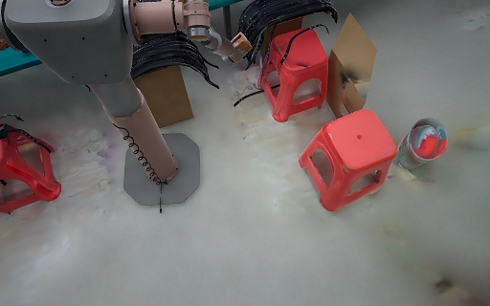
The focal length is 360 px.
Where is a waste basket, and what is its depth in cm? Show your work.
Position in the image: (425, 131)
Endpoints: (401, 166), (443, 124)
Size in the image = sqrt((443 - 401)^2 + (166 - 124)^2) = 59 px
True size: about 35.2 cm
Distance from the camera = focal length * true size / size in the image = 360 * 35.2 / 59 = 214.8 cm
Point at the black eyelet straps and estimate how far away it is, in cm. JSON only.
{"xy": [3, 132], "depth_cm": 185.8}
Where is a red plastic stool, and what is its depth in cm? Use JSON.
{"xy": [308, 59], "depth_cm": 208.7}
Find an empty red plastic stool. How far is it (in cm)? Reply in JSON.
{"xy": [360, 156], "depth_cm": 181.4}
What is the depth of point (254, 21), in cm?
202.0
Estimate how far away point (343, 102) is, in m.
2.291
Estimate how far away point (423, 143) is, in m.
2.118
